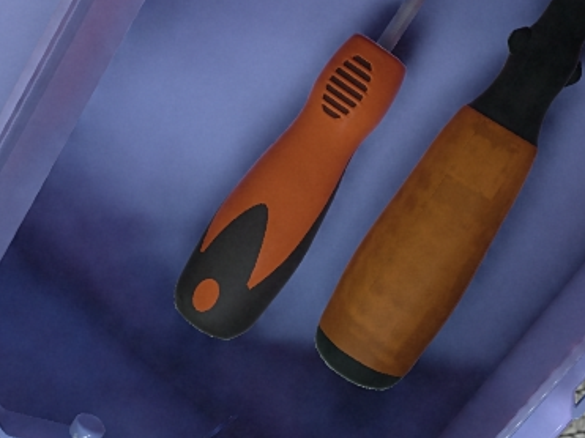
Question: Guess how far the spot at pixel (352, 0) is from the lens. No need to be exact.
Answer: 21 centimetres

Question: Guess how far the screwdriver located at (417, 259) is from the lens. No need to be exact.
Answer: 18 centimetres

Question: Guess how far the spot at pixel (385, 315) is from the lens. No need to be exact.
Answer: 19 centimetres

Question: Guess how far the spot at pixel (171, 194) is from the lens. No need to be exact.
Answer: 23 centimetres

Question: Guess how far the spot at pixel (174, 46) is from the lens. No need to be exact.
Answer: 23 centimetres

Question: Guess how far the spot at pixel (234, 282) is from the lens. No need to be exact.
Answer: 20 centimetres

